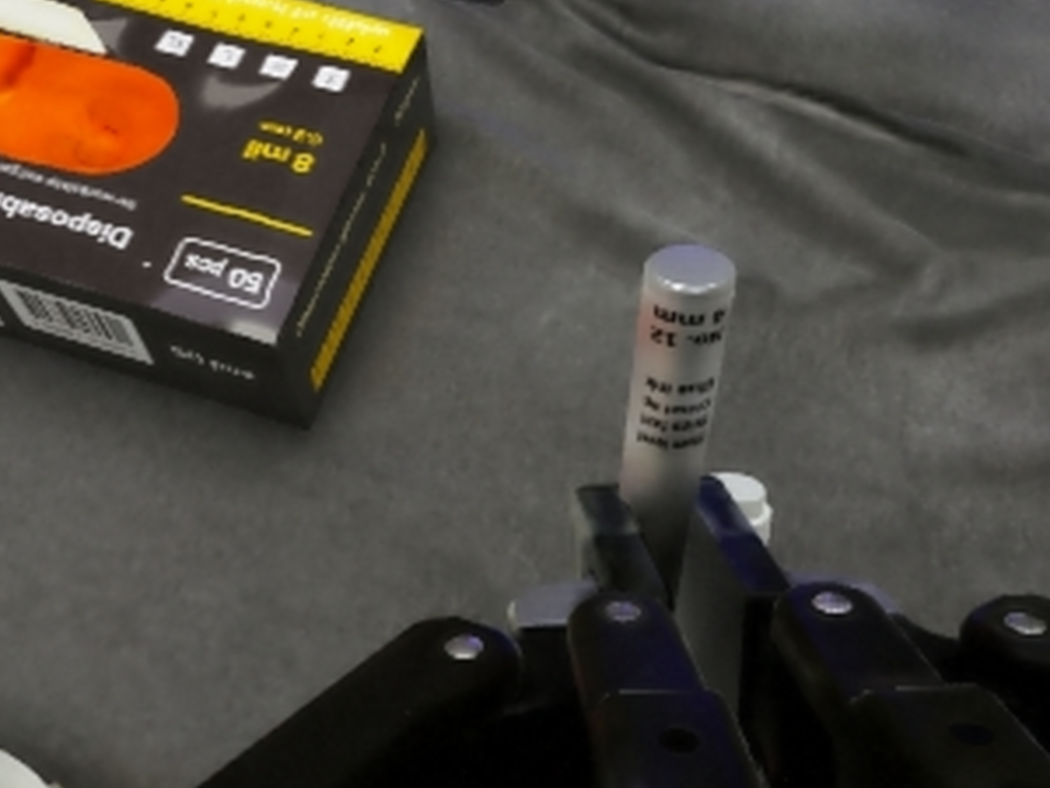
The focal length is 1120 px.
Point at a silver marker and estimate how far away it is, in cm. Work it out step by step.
Location: (666, 478)
Edges: (626, 422), (709, 433)
Size in the image = sqrt((709 - 626)**2 + (433 - 422)**2) = 84 px
True size ~ 1.1 cm
Distance from the camera = focal length * true size / size in the image = 1120 * 1.1 / 84 = 14.7 cm
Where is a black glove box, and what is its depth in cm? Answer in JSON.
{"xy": [64, 173], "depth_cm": 35.7}
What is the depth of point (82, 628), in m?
0.355
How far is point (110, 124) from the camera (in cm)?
37.5
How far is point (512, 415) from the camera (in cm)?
37.8
